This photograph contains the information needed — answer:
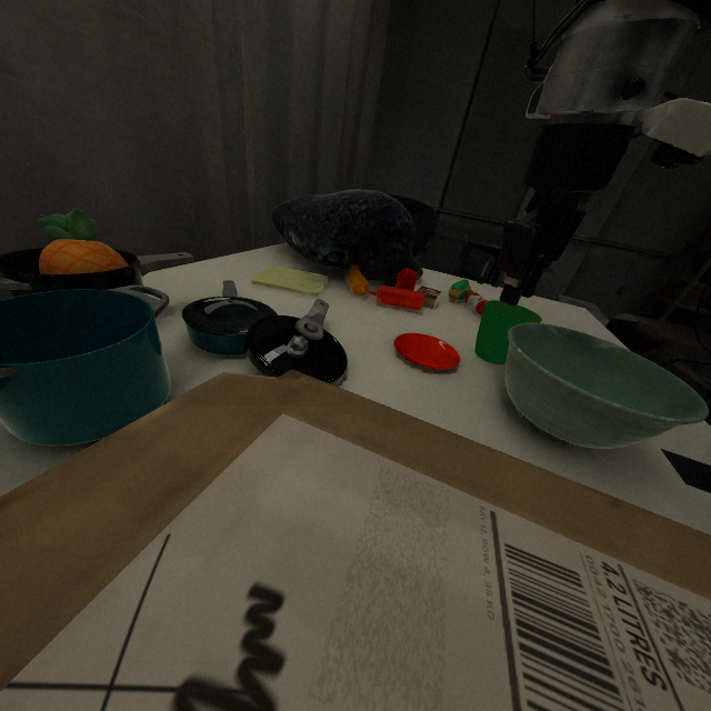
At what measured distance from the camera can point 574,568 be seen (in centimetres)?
8.4

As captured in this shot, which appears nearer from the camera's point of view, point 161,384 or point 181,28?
point 161,384

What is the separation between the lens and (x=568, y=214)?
0.29 meters

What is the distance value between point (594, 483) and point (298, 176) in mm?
1575

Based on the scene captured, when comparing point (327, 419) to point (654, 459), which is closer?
point (327, 419)

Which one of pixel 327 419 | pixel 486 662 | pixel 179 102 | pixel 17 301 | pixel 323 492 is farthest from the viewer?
pixel 179 102

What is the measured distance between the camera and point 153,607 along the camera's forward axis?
58 mm

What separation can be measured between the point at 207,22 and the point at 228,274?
2.299 ft

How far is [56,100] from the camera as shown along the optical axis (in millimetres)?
506

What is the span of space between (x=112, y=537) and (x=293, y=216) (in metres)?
0.70

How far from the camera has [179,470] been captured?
0.281 ft

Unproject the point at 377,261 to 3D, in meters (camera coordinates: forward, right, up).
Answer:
(0.616, 0.049, 0.210)

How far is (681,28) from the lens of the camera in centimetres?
18.8

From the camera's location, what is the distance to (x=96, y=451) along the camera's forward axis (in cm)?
8.6

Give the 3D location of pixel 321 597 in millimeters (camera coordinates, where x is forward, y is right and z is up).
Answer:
(65, -8, -57)

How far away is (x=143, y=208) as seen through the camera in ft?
2.27

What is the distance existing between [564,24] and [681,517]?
0.42 metres
